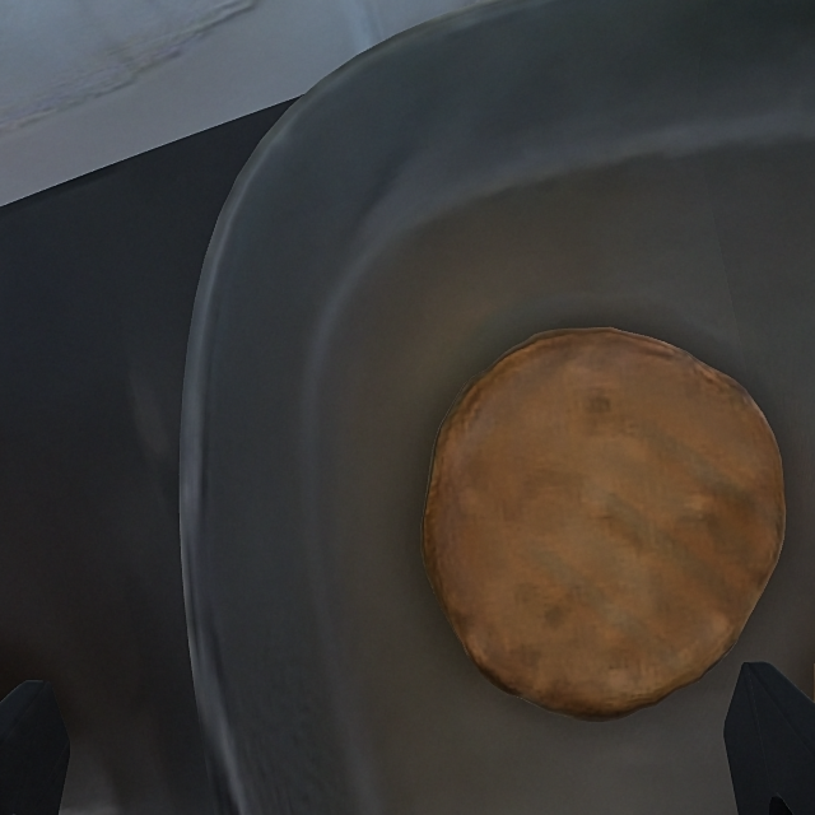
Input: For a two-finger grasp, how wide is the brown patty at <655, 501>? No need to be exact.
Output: 3 inches
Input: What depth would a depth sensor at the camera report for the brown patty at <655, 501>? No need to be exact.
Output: 8 inches
